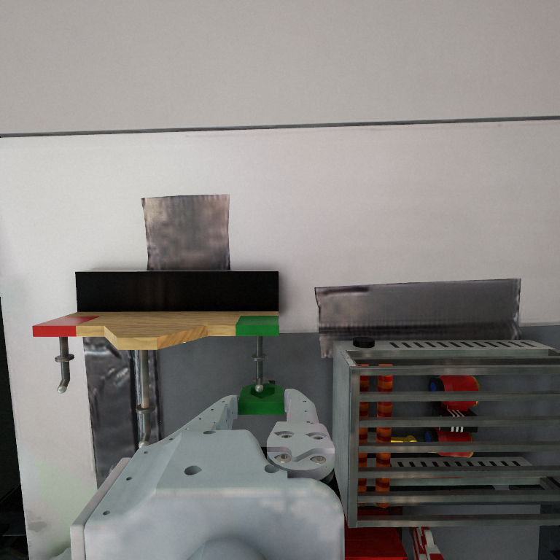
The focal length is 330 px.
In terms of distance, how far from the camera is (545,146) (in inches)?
8.75

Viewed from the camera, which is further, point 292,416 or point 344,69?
point 344,69

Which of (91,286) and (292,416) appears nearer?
(292,416)

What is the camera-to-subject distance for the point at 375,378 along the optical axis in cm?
23.4

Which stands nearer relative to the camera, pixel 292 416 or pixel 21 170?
pixel 292 416

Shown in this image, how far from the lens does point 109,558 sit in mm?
81

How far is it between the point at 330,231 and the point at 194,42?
15.0cm

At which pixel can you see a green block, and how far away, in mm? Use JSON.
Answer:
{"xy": [275, 395], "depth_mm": 181}

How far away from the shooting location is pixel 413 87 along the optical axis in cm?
21.8

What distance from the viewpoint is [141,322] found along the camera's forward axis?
182 mm

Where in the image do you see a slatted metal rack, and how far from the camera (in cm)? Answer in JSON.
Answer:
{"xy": [353, 393], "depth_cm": 17.5}

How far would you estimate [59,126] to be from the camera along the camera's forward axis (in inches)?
8.57

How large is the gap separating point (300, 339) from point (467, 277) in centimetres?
12.3

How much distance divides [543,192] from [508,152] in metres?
0.036

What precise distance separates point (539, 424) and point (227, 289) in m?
0.190

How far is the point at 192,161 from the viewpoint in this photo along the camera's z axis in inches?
8.70

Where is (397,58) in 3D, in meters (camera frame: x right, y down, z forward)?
(0.076, -0.144, 0.216)

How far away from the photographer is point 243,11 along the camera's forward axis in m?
0.213

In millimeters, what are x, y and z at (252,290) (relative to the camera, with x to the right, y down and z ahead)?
(-18, 7, 214)
